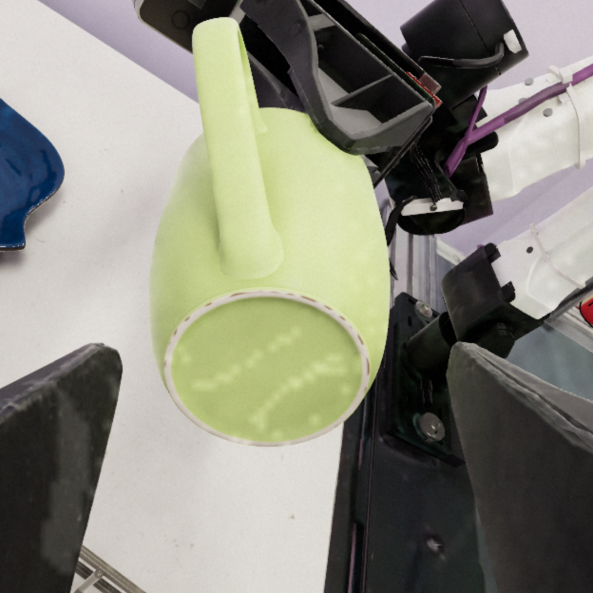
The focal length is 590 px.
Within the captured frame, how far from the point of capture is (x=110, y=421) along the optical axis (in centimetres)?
14.5

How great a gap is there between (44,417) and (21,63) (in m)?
0.614

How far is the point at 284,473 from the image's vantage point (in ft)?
1.611

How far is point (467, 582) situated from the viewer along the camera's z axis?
52.5 centimetres

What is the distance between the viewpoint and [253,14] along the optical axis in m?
0.277

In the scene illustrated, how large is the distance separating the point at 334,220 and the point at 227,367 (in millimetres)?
50

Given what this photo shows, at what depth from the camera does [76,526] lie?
0.410 ft

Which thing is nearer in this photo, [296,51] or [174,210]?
[174,210]

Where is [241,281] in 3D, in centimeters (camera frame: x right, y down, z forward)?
(-1.3, -0.4, 14.5)

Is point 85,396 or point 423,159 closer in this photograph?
point 85,396

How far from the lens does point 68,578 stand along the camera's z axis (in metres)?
0.121

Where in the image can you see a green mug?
(238, 250)

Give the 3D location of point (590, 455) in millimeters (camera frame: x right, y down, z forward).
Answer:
(41, 22, 83)

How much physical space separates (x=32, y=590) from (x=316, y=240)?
0.100m

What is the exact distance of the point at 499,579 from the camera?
12.0 cm

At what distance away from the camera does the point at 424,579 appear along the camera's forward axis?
503 mm

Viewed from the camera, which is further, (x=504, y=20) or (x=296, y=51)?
(x=504, y=20)
